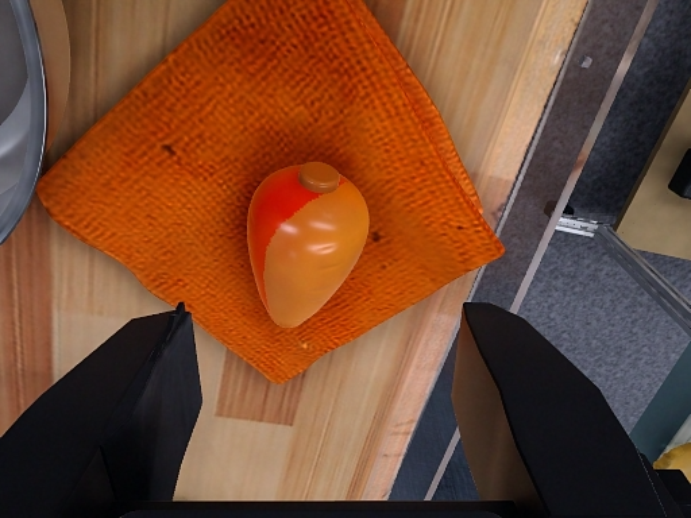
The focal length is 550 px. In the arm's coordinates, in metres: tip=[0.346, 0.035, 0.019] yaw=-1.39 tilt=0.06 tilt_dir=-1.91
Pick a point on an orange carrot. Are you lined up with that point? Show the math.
Orange carrot: pixel (315, 209)
Going straight down, the gripper lands at: (323, 270)
Error right in the picture: about -0.002 m
Error up in the picture: about 0.016 m
Picture right, in the arm's axes = (cos(yaw), sin(yaw)) = (cos(-1.39), sin(-1.39)) = (0.180, -0.984)
Picture up, in the arm's axes = (-sin(yaw), cos(yaw)) = (0.984, 0.180)
Move = error right * picture right + error up * picture up = -0.002 * (0.180, -0.984) + 0.016 * (0.984, 0.180) = (0.015, 0.005) m
Target = tip + move = (0.346, 0.035) + (0.015, 0.005) = (0.361, 0.040) m
Distance to move = sqrt(0.015^2 + 0.005^2) = 0.016 m
Lined up (within 0.02 m)? 0.016 < 0.02, so yes
